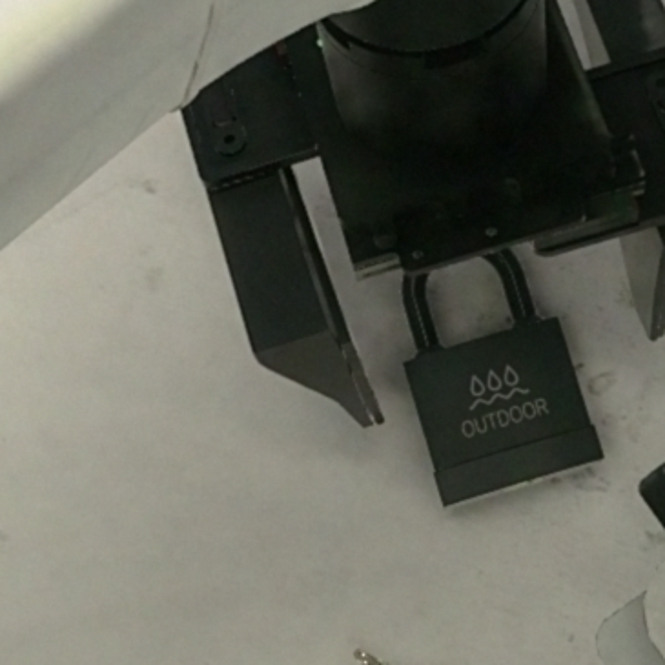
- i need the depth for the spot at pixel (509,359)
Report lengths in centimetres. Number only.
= 57.1
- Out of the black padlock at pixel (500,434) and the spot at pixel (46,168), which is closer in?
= spot at pixel (46,168)
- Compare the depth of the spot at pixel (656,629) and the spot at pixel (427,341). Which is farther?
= spot at pixel (427,341)
